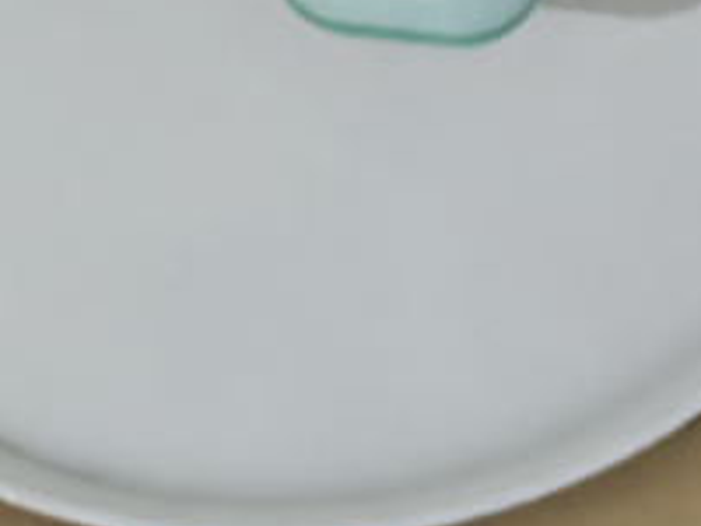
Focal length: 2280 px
### If I'm looking through this camera, how far away is point column 534, row 135?
About 43.8 cm.

### Checking: how far is point column 534, row 475 from point column 562, row 117?
About 7.8 cm.

### What is the distance between the camera and point column 19, row 19?
About 45.2 cm.

### Estimate depth: point column 636, row 510.
About 41.4 cm.

